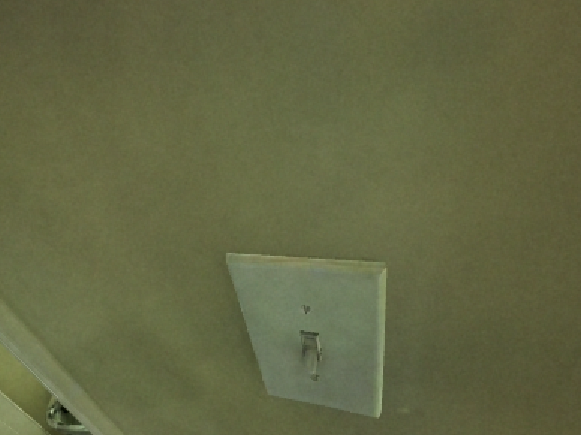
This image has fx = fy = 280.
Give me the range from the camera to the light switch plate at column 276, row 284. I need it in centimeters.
14.1 cm
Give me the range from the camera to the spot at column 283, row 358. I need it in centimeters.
17.0 cm
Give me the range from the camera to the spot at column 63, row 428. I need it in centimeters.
96.3 cm
